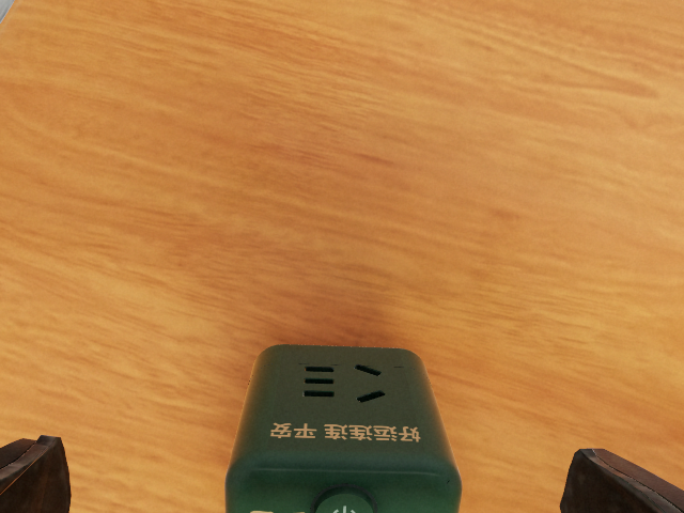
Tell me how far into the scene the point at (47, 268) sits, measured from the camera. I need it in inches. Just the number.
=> 9
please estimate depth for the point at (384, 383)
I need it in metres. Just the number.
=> 0.16
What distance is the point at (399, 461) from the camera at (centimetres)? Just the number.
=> 13
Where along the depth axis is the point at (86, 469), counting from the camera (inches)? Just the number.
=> 8
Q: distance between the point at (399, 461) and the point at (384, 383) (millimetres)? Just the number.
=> 32
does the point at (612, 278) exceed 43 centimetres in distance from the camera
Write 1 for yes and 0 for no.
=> 0
